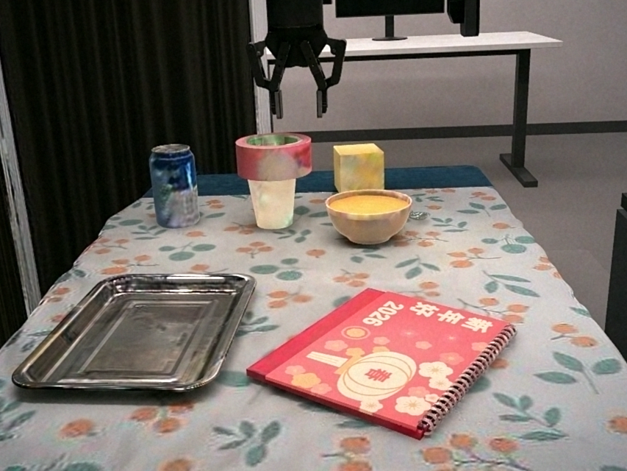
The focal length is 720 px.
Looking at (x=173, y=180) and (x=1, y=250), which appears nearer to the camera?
(x=173, y=180)

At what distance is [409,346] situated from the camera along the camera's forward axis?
0.666m

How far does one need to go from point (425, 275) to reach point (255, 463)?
1.275 feet

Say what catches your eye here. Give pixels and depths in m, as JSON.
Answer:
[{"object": "blue drink can", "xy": [167, 166], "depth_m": 1.031}, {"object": "red calendar", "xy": [399, 378], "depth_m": 0.615}, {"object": "red tape roll", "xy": [261, 155], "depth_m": 0.971}, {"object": "silver metal tray", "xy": [192, 327], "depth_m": 0.748}, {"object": "bowl", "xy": [356, 225], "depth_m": 0.934}]

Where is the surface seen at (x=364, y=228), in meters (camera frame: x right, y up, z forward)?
(0.066, 0.009, 0.934)

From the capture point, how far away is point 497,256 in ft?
2.973

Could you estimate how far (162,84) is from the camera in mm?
1294

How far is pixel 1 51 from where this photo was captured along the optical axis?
3.876 ft

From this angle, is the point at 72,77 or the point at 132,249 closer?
the point at 132,249

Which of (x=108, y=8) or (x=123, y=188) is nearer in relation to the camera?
(x=108, y=8)

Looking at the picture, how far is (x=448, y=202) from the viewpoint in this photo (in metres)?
1.131

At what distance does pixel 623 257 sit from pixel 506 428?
1.896 feet

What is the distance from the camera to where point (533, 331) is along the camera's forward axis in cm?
71.2

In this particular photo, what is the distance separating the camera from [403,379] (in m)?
0.614

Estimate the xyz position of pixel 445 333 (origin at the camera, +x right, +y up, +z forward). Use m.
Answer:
(0.127, -0.094, 0.689)

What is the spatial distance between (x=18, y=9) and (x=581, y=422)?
1057 millimetres

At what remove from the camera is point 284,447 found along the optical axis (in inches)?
21.62

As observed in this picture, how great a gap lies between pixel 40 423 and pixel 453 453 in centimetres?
33.6
